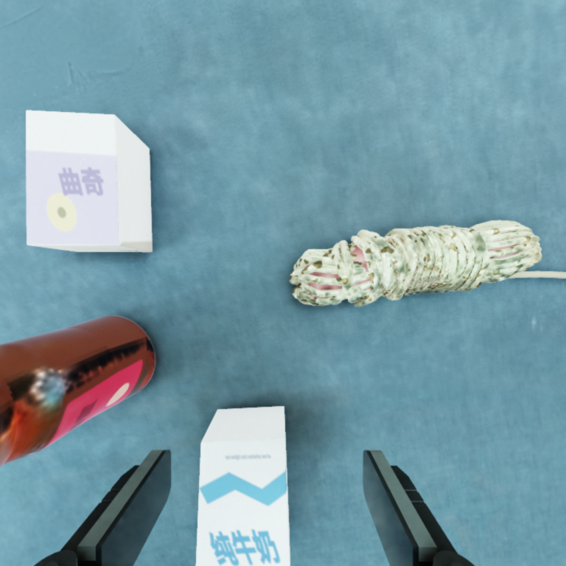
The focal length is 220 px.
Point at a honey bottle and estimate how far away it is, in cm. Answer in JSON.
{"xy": [38, 408], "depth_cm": 10.1}
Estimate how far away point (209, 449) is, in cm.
14.7
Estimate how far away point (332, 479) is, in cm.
18.7
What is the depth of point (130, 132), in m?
0.158
